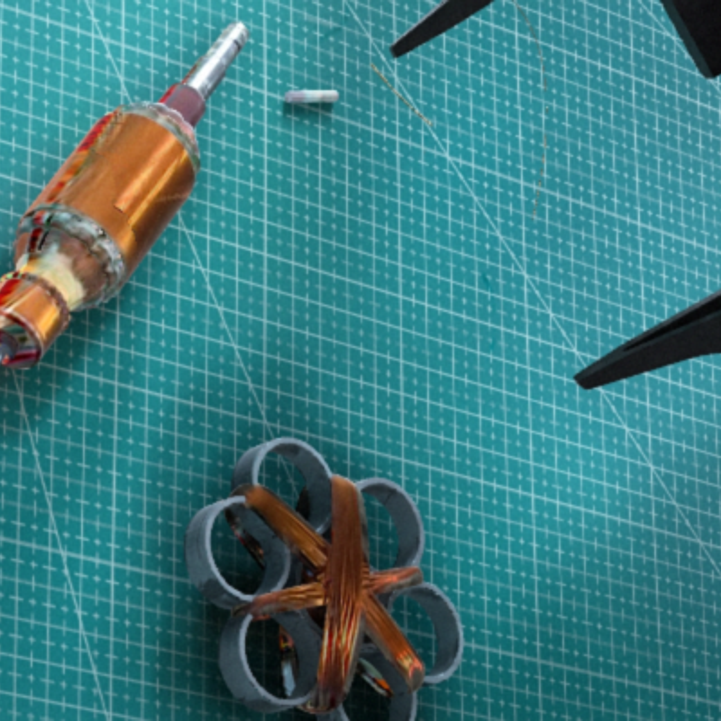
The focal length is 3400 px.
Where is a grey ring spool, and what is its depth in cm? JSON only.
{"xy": [365, 640], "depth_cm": 92.0}
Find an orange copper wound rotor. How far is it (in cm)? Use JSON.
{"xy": [35, 301], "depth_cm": 85.7}
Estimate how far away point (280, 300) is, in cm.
94.6
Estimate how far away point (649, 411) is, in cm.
103.3
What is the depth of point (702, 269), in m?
1.07
